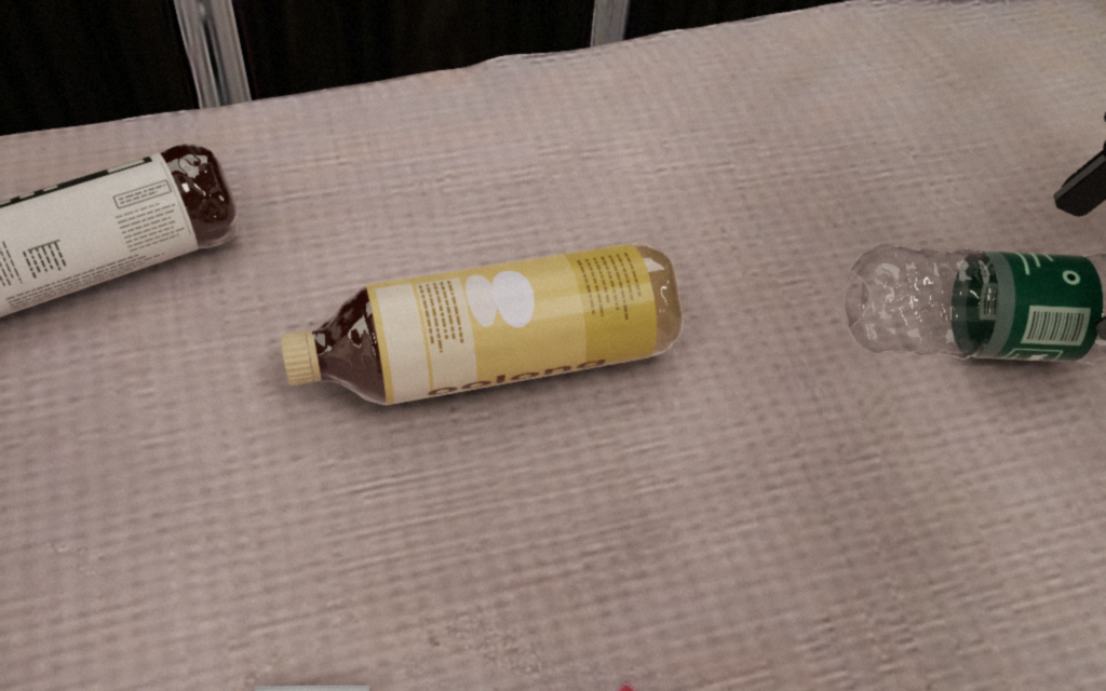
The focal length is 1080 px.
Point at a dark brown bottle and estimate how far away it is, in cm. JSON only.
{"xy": [151, 197], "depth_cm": 57.3}
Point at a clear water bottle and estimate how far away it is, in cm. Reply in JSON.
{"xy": [907, 317], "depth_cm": 56.6}
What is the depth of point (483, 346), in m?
0.53
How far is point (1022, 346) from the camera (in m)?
0.58
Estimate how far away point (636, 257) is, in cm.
55.7
